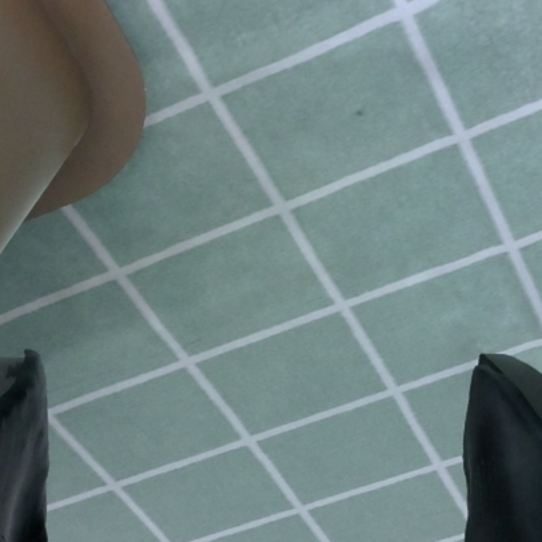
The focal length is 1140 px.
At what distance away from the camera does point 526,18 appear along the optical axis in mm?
256

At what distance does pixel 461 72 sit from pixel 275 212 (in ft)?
0.19

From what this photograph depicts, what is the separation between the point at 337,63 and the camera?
26.1 centimetres

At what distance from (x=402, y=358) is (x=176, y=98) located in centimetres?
11.1

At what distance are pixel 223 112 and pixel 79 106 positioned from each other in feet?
0.12

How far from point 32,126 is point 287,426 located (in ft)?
0.49

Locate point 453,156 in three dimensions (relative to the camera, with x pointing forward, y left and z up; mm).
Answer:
(282, -45, 28)

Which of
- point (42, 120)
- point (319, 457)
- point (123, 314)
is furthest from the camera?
point (319, 457)

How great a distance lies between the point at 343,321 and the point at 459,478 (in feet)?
0.27

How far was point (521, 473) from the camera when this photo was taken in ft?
0.41

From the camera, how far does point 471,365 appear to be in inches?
13.16

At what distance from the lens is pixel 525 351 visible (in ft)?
1.09

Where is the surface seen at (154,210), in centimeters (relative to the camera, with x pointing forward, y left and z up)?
(28.8, 3.0, 1.5)

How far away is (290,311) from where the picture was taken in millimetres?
316

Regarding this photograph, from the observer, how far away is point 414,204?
0.956 feet

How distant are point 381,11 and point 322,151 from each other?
0.131 feet

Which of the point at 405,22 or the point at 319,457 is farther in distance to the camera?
the point at 319,457

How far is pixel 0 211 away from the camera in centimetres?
21.9

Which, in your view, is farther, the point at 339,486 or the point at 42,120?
the point at 339,486

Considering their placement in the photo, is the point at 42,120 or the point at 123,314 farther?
the point at 123,314

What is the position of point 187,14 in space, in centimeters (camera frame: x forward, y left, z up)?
(25.0, 1.8, 5.7)

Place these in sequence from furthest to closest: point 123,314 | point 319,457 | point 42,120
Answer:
point 319,457, point 123,314, point 42,120

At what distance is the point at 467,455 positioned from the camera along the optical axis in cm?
14.6
